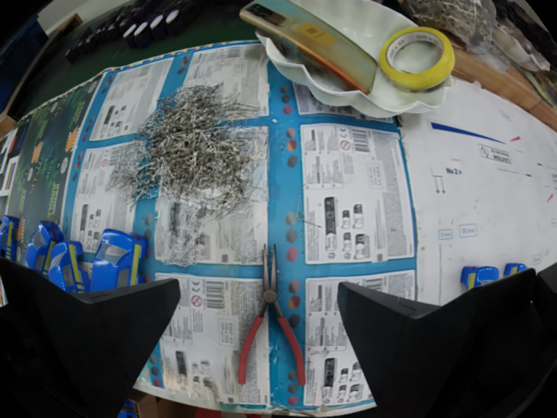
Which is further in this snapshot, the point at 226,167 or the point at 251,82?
the point at 251,82

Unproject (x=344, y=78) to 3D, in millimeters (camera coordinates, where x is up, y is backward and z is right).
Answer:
(133, -194, 68)

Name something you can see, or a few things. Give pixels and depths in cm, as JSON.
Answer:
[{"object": "red handled pliers", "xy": [271, 294], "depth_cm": 17.1}, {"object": "yellow tape roll", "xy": [423, 83], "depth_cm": 18.4}, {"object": "smartphone", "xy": [290, 22], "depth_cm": 17.3}]

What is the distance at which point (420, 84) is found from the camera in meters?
0.187

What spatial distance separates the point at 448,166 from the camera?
7.80 inches

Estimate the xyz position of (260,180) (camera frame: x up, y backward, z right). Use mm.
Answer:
(26, -199, -17)

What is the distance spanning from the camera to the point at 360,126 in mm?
211

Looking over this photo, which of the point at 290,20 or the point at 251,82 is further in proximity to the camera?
the point at 251,82

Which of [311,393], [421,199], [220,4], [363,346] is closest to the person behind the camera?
[363,346]

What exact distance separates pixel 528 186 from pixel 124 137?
1.957 feet

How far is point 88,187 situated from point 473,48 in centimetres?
58.3

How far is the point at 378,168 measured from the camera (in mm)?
200

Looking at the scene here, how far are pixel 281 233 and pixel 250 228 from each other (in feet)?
0.088

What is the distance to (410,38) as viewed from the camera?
0.197 metres

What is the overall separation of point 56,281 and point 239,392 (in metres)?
0.222

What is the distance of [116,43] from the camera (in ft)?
0.990

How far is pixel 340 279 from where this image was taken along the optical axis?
0.579 ft

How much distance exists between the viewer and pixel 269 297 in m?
0.171
